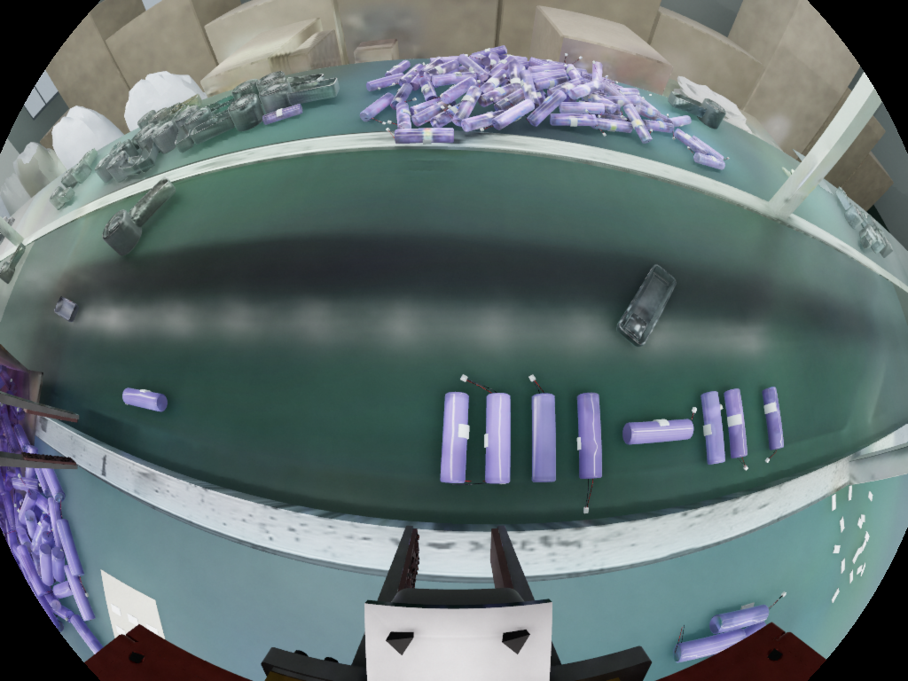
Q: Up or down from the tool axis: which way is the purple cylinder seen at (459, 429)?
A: up
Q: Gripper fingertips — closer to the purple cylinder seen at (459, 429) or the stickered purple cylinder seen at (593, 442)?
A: the purple cylinder
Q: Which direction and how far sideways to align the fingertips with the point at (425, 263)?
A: left by 28mm
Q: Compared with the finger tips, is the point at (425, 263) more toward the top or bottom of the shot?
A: top
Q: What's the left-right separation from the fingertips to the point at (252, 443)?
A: left by 174mm
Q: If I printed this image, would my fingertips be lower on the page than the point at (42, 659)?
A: no
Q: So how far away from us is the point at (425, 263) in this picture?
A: 313mm
